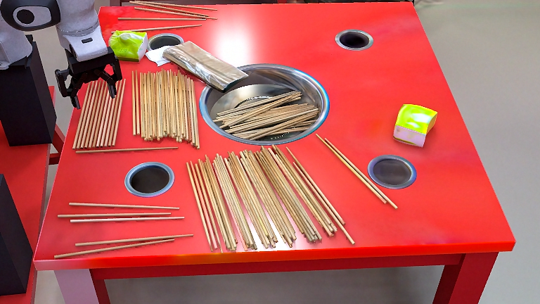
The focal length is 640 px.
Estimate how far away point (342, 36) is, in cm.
210.9
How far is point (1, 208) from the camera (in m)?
1.575
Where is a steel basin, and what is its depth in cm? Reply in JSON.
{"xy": [247, 93], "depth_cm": 196.2}
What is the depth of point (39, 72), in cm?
206.6
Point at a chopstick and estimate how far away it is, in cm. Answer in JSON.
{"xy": [243, 191], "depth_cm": 155.4}
